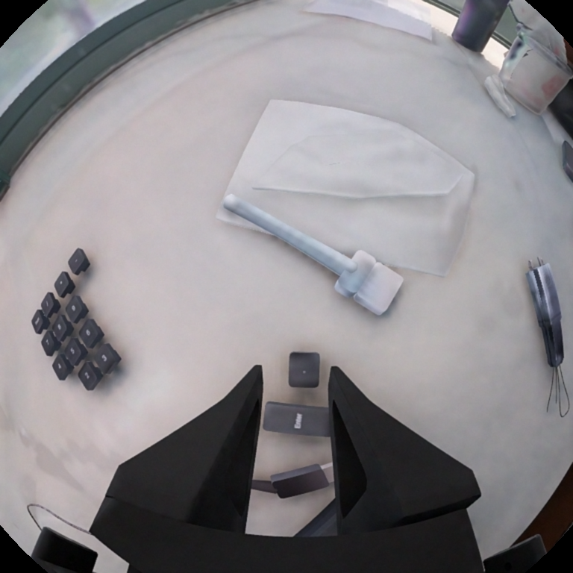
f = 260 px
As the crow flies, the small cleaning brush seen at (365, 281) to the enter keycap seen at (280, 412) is 0.083 m.
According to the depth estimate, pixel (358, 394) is 0.076 m from the camera.
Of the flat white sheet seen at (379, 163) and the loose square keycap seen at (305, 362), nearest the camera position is the loose square keycap.
